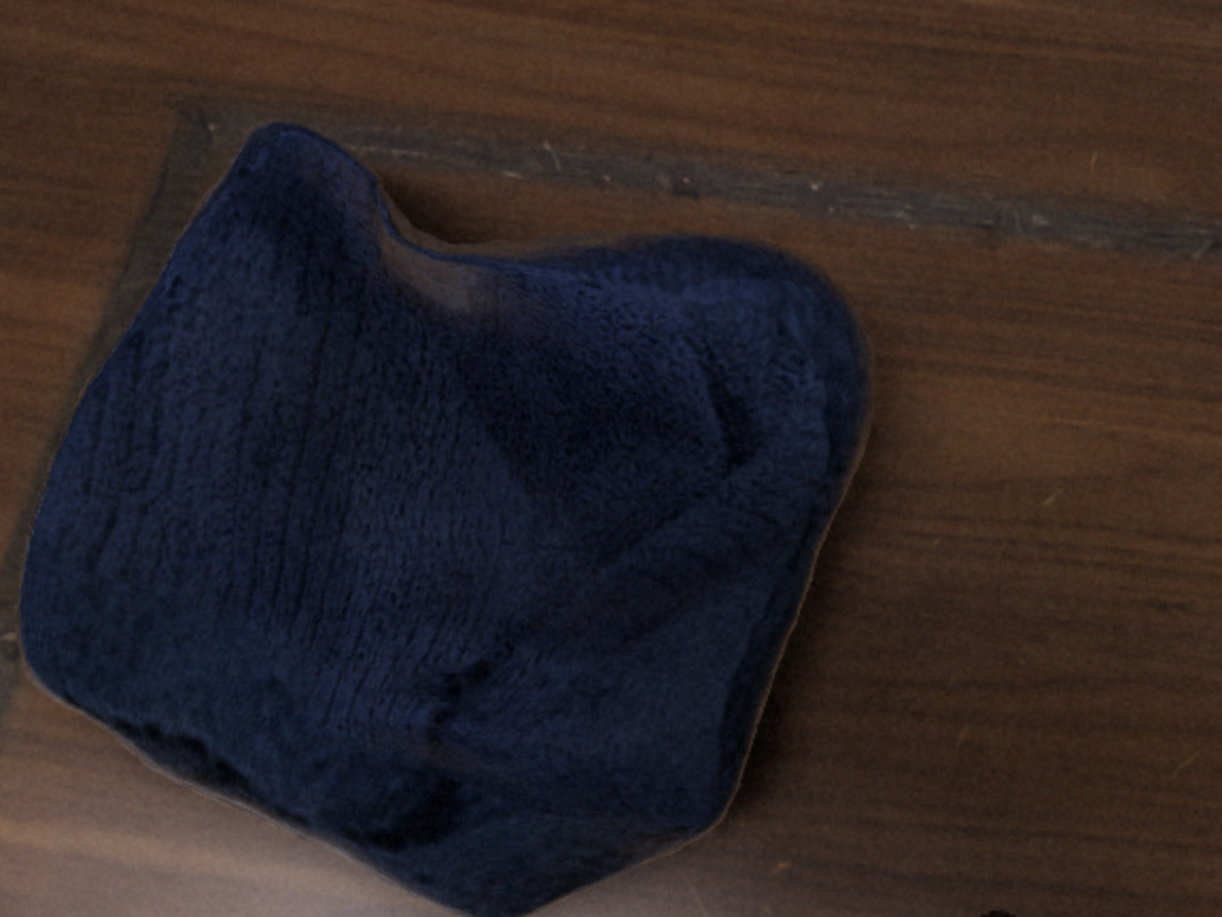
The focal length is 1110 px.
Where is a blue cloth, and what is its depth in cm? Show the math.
Location: (575, 434)
Edge pixels: (87, 381), (786, 644)
Size in pixels = sqrt((786 - 87)^2 + (644 - 381)^2) = 747 px
Physical size ≈ 21.8 cm
Depth = focal length * physical size / size in pixels = 1110 * 21.8 / 747 = 32.4 cm
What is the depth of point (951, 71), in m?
0.43
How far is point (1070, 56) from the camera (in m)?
0.44
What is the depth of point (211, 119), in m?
0.42
